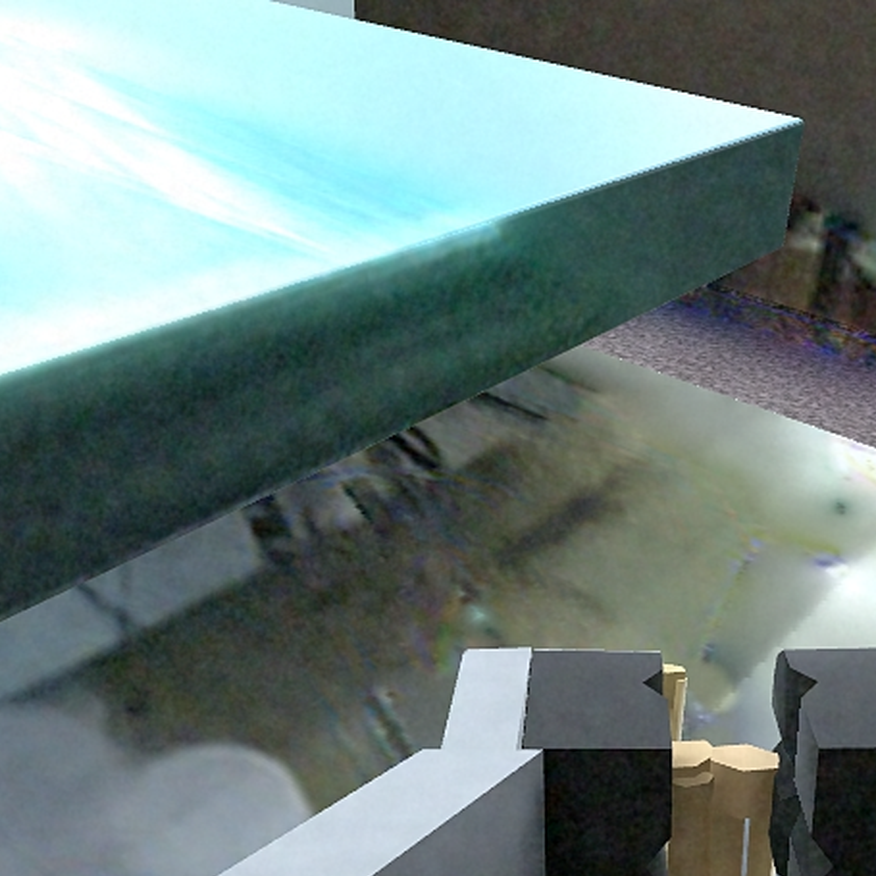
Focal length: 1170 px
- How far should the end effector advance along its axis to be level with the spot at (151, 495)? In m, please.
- Estimated 0.284 m.
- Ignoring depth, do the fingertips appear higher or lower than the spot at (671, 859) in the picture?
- The fingertips are higher in the picture.
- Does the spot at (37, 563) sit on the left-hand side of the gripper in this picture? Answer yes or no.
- Yes.
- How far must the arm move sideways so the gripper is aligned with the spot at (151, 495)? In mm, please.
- Approximately 155 mm to the left.
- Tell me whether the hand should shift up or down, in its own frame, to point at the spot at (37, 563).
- You'd move down.
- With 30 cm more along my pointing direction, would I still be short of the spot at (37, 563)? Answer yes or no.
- No.
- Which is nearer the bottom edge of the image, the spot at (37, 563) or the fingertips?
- The fingertips are nearer the bottom of the image than the spot at (37, 563).
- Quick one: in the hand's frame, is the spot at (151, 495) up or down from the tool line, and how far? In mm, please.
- It's 76 mm down in the gripper's frame.
